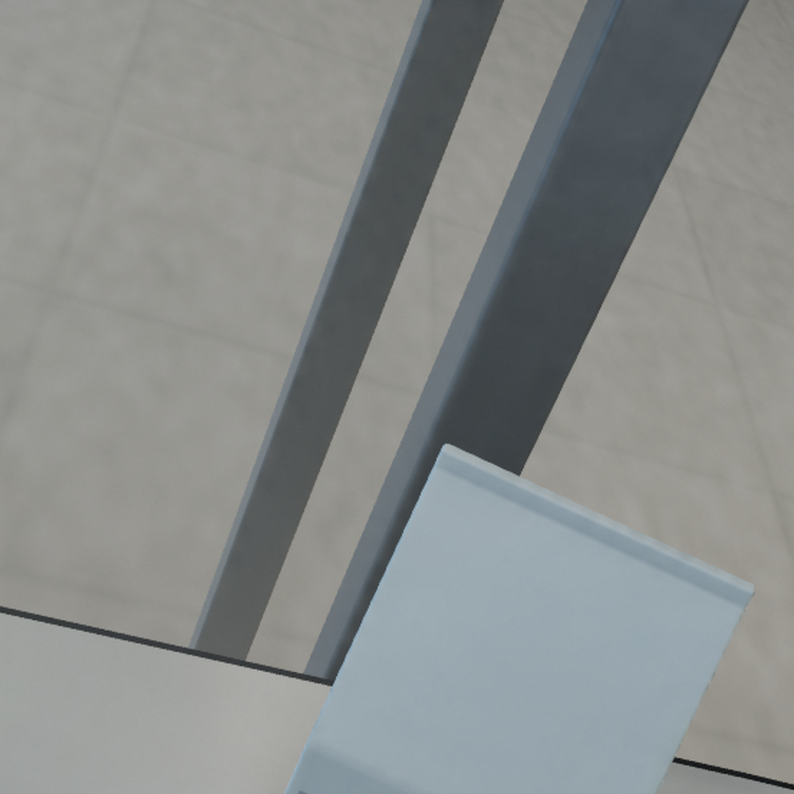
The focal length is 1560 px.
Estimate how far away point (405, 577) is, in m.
0.175
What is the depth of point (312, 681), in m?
0.258
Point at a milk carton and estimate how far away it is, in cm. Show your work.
Pixel: (467, 642)
Edge pixels: (356, 633), (666, 776)
Size in pixels = √((666 - 356)² + (776 - 633)²) = 341 px
Physical size ≈ 3.9 cm
Depth = focal length × physical size / size in pixels = 1560 × 3.9 / 341 = 17.8 cm
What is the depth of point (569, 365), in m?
0.425
